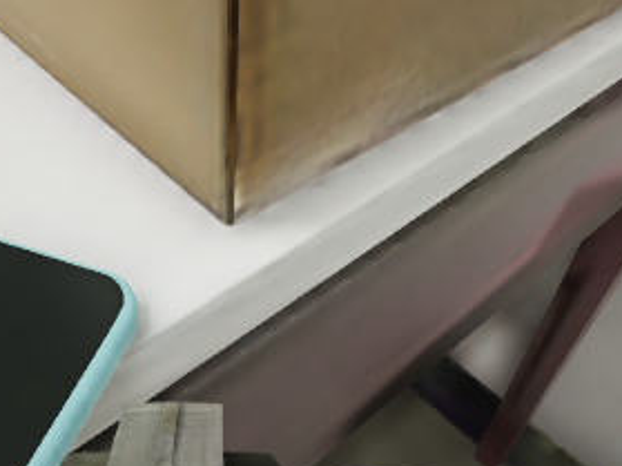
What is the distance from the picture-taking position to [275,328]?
198 mm

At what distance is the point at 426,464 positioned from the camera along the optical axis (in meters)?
0.94

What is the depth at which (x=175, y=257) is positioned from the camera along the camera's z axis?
0.543 feet

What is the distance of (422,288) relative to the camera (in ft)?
0.89

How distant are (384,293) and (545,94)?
8.7 centimetres

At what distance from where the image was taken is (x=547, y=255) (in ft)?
1.30

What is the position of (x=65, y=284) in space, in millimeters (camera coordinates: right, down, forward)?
(-55, 12, 143)

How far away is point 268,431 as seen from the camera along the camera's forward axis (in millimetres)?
242

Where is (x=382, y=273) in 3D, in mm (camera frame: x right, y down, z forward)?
(23, 14, 231)

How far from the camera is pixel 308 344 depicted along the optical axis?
8.70 inches

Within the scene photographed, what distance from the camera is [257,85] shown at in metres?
0.15

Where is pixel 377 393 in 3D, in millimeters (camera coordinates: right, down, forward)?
(30, 75, 315)

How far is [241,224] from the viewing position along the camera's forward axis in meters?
0.18

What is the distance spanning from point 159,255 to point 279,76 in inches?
2.10
